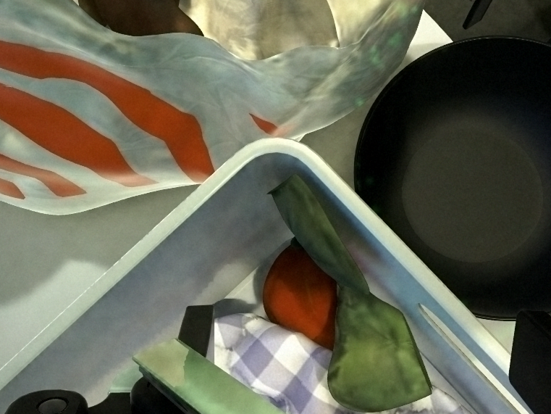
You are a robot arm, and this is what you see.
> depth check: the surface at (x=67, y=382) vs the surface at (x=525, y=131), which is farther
The surface at (x=525, y=131)
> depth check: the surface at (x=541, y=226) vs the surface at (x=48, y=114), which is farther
The surface at (x=541, y=226)
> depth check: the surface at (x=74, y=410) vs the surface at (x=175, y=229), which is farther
The surface at (x=175, y=229)
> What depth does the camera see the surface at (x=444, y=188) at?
16.5 inches
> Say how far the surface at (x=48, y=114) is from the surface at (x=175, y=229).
3.7 inches
